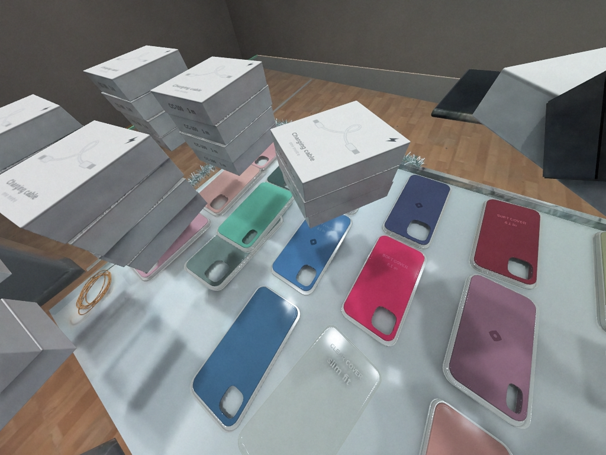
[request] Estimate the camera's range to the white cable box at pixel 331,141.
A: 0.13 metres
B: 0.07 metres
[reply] A
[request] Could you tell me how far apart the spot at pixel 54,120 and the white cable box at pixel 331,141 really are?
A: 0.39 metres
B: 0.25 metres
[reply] B
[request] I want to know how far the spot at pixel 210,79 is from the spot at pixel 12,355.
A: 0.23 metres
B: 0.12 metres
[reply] A
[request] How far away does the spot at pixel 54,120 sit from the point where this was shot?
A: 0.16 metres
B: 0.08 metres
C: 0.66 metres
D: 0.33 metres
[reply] A
